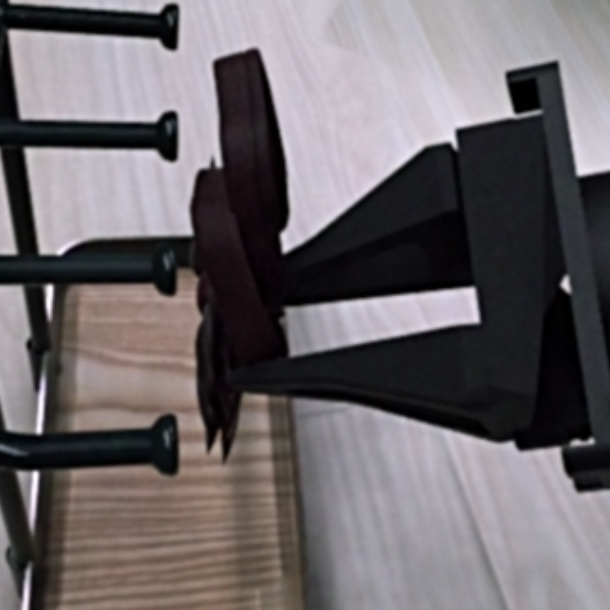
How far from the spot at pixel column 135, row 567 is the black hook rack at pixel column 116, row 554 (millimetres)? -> 9 mm
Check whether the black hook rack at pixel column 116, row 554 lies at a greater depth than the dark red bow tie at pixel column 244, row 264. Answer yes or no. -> yes
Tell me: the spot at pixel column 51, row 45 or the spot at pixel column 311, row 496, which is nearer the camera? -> the spot at pixel column 311, row 496
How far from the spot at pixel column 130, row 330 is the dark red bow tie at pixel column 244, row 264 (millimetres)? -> 199 mm
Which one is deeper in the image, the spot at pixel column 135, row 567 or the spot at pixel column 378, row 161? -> the spot at pixel column 378, row 161
